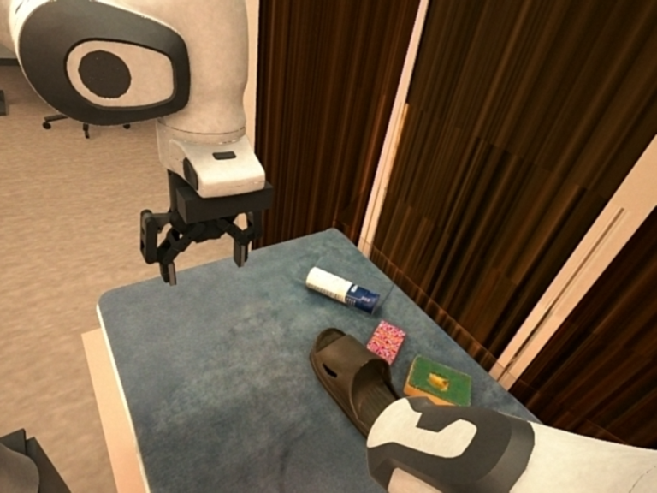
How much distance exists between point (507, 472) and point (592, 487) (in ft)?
0.131

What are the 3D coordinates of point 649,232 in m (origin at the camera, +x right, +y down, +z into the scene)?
(0.524, -0.023, 0.592)

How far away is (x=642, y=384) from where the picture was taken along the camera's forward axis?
73.8 centimetres

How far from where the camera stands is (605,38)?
0.576 metres

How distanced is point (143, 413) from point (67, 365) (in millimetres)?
1082

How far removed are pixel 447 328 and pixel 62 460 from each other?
1273 mm

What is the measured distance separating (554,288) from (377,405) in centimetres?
41.6

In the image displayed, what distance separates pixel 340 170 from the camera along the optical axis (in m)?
1.178

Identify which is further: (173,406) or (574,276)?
(574,276)

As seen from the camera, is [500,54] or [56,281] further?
[56,281]

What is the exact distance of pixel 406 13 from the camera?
869mm

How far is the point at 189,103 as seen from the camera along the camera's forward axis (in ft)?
1.047

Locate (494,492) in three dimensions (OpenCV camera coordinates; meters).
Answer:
(0.088, 0.130, 0.192)

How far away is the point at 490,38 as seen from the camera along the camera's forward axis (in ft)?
2.398

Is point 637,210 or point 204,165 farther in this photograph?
point 637,210

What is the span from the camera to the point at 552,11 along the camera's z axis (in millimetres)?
628

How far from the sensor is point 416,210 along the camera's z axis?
100.1 centimetres
